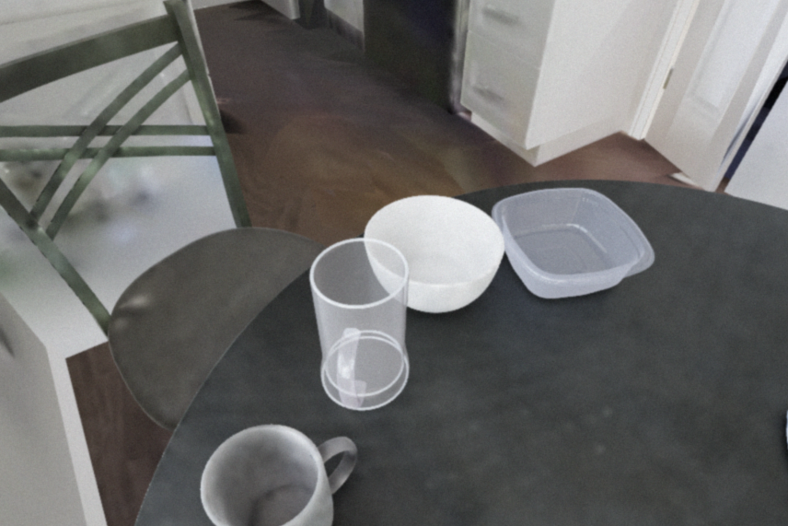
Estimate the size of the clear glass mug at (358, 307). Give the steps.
Real size ~ 15.9 cm
Opposite edges: (358, 238), (360, 409)
Size in the image = sqrt((360 - 358)**2 + (409 - 238)**2) = 171 px
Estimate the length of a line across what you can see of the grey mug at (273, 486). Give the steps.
Real size ~ 10.3 cm
Opposite edges: (207, 462), (333, 509)
Size in the image = sqrt((333 - 207)**2 + (509 - 462)**2) = 134 px
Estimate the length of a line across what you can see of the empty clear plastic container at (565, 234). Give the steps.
Real size ~ 16.2 cm
Opposite edges: (510, 261), (627, 215)
Size in the image = sqrt((627 - 510)**2 + (261 - 215)**2) = 126 px
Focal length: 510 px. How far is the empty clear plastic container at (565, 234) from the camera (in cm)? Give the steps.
Distance from the camera = focal length * real size / size in the image = 510 * 16.2 / 126 = 65.6 cm
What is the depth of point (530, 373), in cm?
55.5
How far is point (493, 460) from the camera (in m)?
0.488
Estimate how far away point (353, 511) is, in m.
0.455
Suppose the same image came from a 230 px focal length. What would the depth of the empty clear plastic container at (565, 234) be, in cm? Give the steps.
Distance from the camera = focal length * real size / size in the image = 230 * 16.2 / 126 = 29.6 cm
